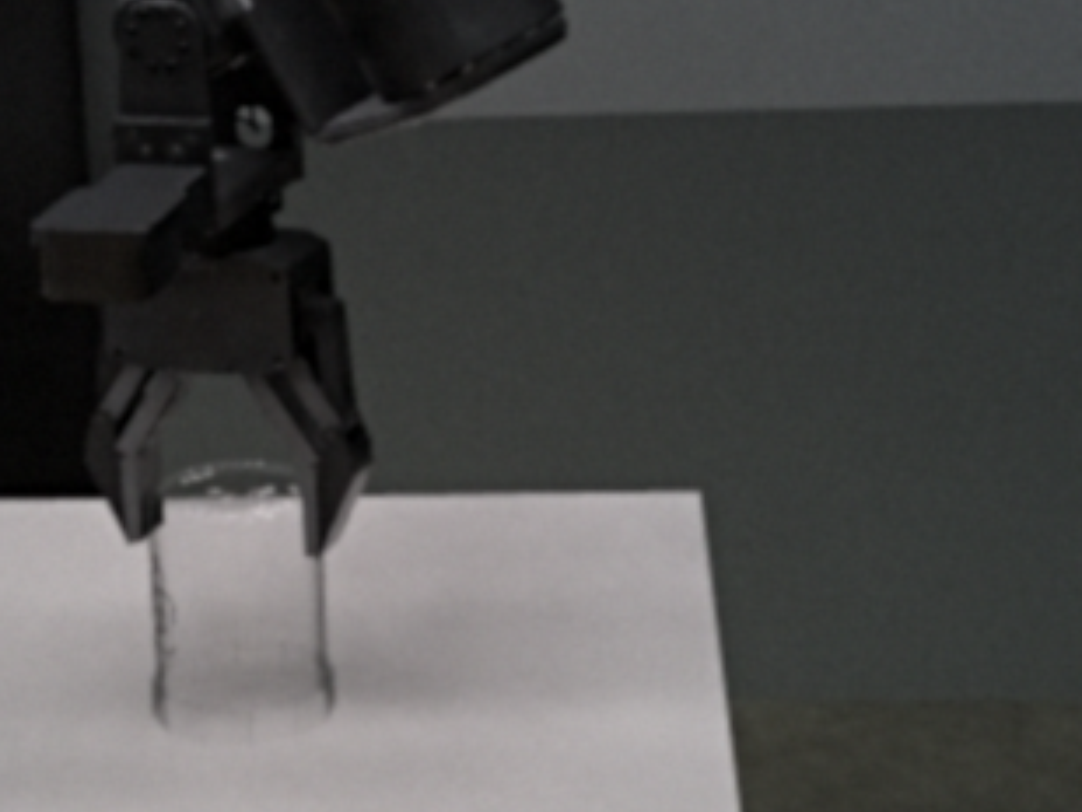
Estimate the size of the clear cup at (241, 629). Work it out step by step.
Real size ≈ 11.7 cm
Endpoints: (238, 462), (244, 744)
Apparent size = √((244 - 238)² + (744 - 462)²) = 282 px
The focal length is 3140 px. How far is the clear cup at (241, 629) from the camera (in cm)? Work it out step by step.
Depth = focal length · real size / apparent size = 3140 · 11.7 / 282 = 130.3 cm
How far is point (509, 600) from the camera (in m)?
1.42
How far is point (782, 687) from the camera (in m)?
3.06
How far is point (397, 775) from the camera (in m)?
1.24
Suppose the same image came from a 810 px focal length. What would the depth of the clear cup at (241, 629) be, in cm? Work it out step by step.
Depth = focal length · real size / apparent size = 810 · 11.7 / 282 = 33.6 cm
